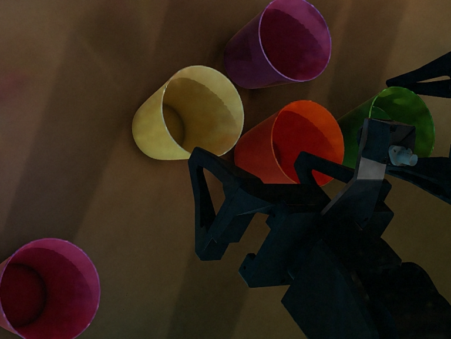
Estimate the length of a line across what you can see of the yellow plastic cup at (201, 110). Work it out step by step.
Real span ≈ 9.5 cm
Opposite edges: (133, 116), (243, 107)
Apparent span = √((243 − 133)² + (116 − 107)²) = 110 px
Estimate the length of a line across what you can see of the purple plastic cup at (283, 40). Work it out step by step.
Real span ≈ 9.9 cm
Opposite edges: (223, 50), (329, 34)
Apparent span = √((329 − 223)² + (50 − 34)²) = 107 px
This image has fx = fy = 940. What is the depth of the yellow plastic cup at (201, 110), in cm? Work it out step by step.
Depth = focal length × real span / apparent span = 940 × 9.5 / 110 = 81.2 cm
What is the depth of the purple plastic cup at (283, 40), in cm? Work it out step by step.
Depth = focal length × real span / apparent span = 940 × 9.9 / 107 = 87.0 cm
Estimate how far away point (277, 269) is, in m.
0.621
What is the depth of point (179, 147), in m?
0.741
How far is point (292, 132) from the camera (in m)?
0.864
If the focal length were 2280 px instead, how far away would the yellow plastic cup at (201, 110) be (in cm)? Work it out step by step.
Depth = focal length × real span / apparent span = 2280 × 9.5 / 110 = 196.9 cm
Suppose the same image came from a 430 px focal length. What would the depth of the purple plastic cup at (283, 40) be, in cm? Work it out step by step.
Depth = focal length × real span / apparent span = 430 × 9.9 / 107 = 39.8 cm
